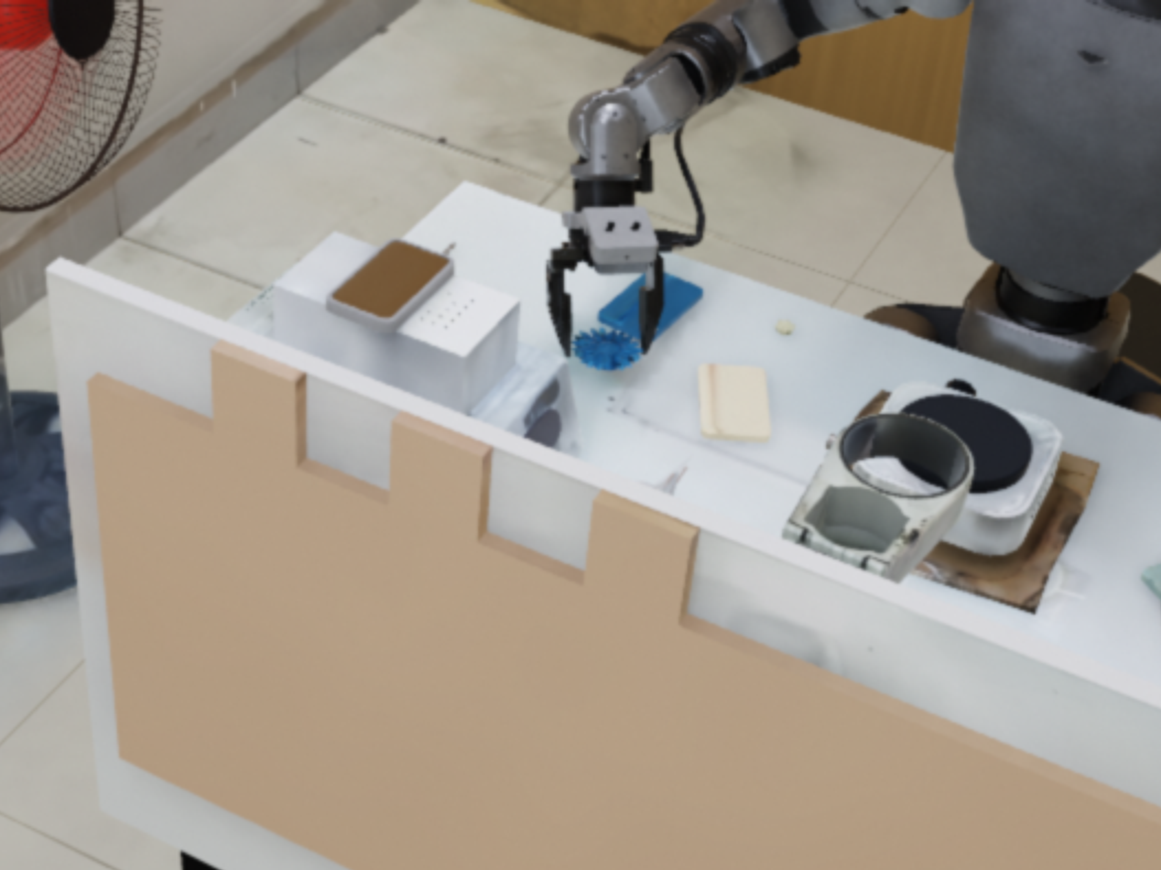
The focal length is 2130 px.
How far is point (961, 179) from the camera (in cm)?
174.2
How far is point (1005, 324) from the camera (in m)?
1.825
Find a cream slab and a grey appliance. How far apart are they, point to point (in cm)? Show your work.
Cream slab: at (747, 421), depth ≈ 169.0 cm
Grey appliance: at (849, 536), depth ≈ 133.3 cm
Offset in the image plane ≈ 8.4 cm
Depth offset = 169.0 − 133.3 = 35.7 cm
Distance = √(offset in the image plane² + depth offset²) = √(8.4² + 35.7²) = 36.7 cm
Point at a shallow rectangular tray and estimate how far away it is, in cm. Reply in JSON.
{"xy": [375, 300], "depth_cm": 154.0}
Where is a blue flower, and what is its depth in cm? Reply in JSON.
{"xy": [611, 346], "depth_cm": 171.0}
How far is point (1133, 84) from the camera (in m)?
1.569
